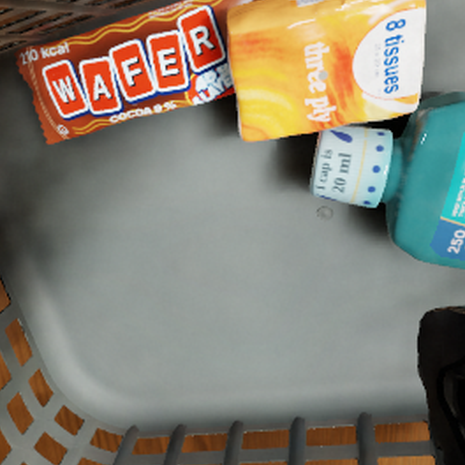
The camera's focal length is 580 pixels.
Before grasping, in my camera's picture, do I need to go up or down to point straight at the orange tissue pack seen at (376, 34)?
Nudge it up.
Is the grey plastic basket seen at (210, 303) positioned less than 100 mm from the arm's fingertips? Write 1 for yes and 0 for no.
0
Approach-axis distance from fingertips to the orange tissue pack, please.
About 136 mm, forward only.
Q: lateral offset of the orange tissue pack from the end effector's fingertips.
My estimate is 77 mm right.
